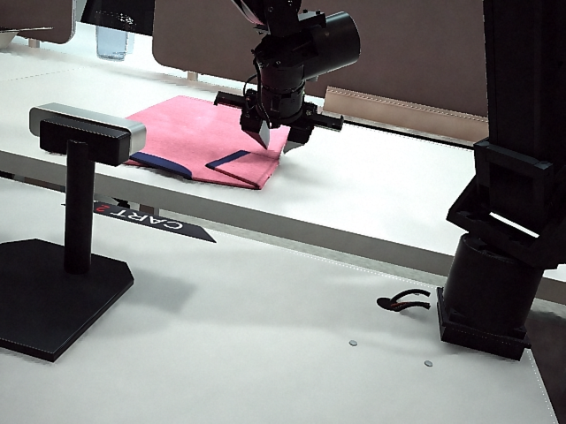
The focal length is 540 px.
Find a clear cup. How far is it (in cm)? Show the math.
Location: (105, 32)
Edge pixels: (95, 36), (134, 36)
Size in the image = 134 − 95 = 39 px
Physical size ≈ 9.3 cm
Depth = focal length × physical size ÷ size in the image = 540 × 9.3 ÷ 39 = 128.8 cm
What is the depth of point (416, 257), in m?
0.564
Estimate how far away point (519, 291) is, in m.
0.372
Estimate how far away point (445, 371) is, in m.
0.360
